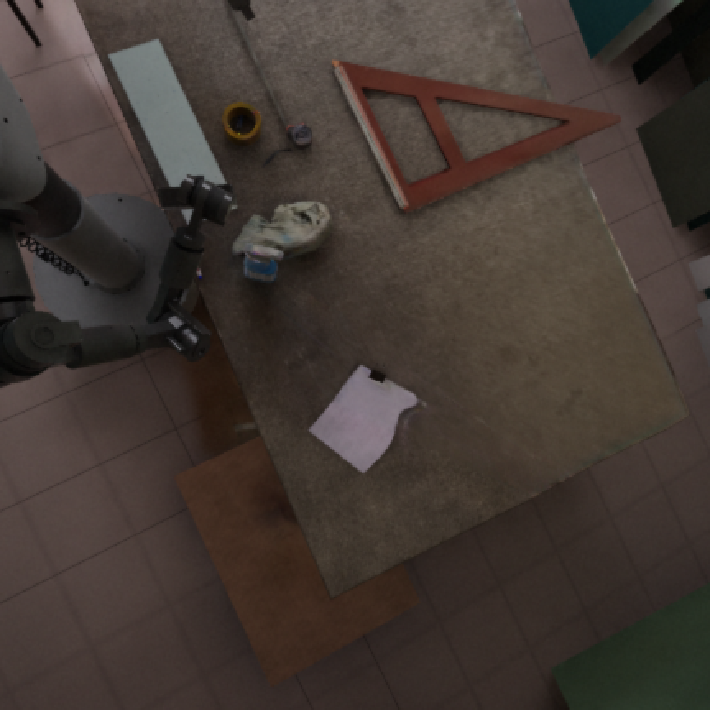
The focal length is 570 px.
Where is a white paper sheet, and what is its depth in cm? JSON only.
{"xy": [362, 441], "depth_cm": 159.3}
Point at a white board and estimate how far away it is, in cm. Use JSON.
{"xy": [184, 135], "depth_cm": 155.7}
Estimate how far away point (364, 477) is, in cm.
158.9
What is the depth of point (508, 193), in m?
1.744
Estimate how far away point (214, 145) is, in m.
1.576
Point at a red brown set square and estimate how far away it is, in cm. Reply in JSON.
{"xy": [413, 191], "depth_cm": 166.7}
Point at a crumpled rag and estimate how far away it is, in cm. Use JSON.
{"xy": [293, 232], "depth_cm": 155.4}
